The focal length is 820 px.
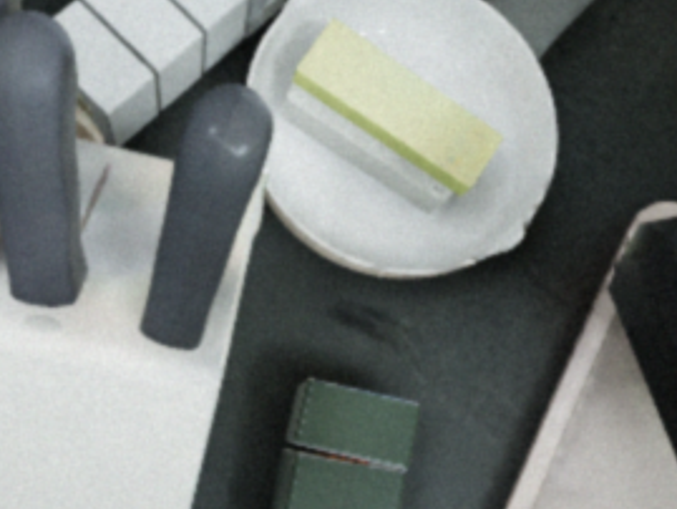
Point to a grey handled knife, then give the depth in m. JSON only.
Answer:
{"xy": [200, 258], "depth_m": 0.141}

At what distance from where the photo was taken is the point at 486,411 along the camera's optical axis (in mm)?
309

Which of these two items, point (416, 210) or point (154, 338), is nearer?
point (154, 338)

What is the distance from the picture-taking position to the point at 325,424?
259 millimetres

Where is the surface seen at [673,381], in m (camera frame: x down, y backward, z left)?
(0.026, -0.168, -0.069)

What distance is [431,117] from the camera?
0.946 feet

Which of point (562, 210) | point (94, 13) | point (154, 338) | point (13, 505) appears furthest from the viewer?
point (562, 210)

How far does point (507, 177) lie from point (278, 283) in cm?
10.0

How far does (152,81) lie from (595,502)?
0.222m

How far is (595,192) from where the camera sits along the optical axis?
0.336 metres

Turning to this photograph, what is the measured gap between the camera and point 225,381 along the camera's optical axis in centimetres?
29.4

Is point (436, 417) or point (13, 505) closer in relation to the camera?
point (13, 505)

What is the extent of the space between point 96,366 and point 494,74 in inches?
8.75

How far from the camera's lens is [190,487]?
0.620 ft

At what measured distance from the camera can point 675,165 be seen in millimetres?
345

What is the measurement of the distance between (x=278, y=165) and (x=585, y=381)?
0.464 feet

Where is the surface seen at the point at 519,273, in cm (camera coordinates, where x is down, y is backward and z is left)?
(0.7, -32.3, -7.2)

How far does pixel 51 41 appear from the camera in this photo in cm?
12.9
